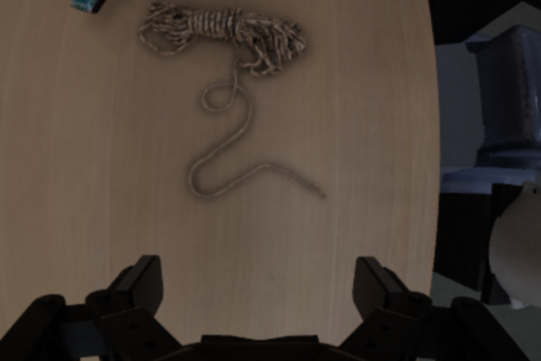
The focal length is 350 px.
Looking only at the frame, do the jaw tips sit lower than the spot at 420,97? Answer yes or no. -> Yes.
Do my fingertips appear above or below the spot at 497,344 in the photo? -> Above.
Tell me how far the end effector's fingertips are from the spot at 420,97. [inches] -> 14.7
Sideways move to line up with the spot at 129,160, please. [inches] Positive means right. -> -6.2
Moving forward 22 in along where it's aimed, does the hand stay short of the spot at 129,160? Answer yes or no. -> No.
